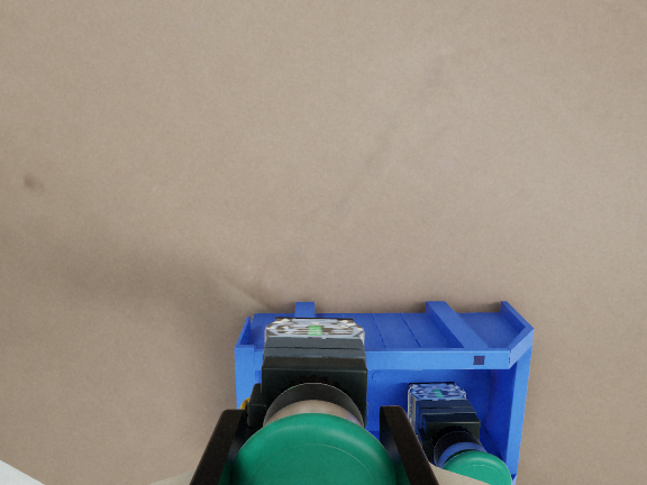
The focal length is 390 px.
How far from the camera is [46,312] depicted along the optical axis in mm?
265

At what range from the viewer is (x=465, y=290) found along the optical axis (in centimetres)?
27.4

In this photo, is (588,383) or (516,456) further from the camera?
(588,383)

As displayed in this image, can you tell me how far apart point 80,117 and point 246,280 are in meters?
0.149

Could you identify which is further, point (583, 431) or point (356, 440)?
point (583, 431)

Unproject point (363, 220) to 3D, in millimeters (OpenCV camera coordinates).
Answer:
(27, -15, 261)

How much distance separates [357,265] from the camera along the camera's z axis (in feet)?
0.876

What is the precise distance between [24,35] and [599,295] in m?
0.414

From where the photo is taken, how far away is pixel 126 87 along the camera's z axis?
23.8 cm

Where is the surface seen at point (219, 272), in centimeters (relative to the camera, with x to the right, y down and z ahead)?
(-7.2, 2.1, 26.4)

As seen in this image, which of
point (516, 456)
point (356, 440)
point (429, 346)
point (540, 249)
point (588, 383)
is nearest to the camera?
point (356, 440)

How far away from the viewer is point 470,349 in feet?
0.667

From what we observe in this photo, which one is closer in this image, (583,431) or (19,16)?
(19,16)

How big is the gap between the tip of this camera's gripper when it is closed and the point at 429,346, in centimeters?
13.2

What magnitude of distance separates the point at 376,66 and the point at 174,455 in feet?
1.029

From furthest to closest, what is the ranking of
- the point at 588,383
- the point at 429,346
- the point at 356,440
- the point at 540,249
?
1. the point at 588,383
2. the point at 540,249
3. the point at 429,346
4. the point at 356,440

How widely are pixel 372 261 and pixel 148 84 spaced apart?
18.4cm

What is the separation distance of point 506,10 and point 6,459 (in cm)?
47.1

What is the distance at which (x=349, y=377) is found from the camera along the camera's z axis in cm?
11.9

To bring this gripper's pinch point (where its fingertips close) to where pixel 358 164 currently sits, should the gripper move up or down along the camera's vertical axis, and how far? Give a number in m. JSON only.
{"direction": "up", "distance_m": 0.107}

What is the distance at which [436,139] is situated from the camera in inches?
9.94

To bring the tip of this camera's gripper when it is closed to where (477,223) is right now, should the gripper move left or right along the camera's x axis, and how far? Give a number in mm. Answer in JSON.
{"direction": "right", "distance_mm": 107}

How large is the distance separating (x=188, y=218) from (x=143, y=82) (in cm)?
8.9

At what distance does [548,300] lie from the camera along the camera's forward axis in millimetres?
277

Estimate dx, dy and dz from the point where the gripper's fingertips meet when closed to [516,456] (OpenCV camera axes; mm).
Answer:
(125, 79, 138)

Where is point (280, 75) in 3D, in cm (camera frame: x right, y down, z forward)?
(-2.7, -10.4, 24.1)

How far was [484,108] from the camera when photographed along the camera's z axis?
9.83 inches
